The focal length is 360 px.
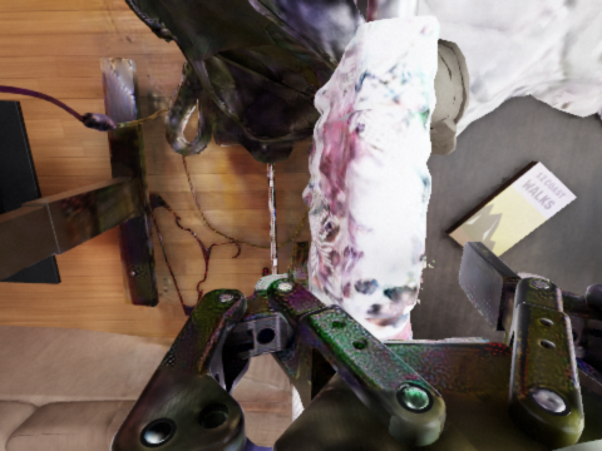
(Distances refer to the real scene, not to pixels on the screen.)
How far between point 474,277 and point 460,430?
0.088 metres

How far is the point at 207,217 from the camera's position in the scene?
1.077m

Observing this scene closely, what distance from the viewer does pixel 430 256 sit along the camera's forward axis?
24.27 inches

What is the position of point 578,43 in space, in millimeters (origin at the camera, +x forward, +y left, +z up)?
(448, -354, 233)

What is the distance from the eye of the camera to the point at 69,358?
3.432 feet

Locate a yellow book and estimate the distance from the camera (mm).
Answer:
(484, 223), 576 mm

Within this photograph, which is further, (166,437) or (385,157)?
(385,157)

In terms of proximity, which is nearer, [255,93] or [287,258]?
[255,93]

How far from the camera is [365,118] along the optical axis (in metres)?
0.152

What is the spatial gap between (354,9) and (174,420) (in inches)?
9.54

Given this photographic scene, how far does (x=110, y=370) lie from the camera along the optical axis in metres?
1.006

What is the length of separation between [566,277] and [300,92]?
64.1 centimetres

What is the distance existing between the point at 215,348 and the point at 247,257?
3.386 ft

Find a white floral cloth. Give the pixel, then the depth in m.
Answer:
(371, 211), 0.162 m

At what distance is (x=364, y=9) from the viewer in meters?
0.510

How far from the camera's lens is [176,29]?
0.454 metres

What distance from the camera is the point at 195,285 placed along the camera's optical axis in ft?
3.746

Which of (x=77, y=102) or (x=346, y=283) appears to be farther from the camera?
(x=77, y=102)

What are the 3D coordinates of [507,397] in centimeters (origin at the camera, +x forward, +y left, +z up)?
(7.6, -4.4, -3.7)

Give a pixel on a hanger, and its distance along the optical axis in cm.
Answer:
(154,202), 106.3 cm
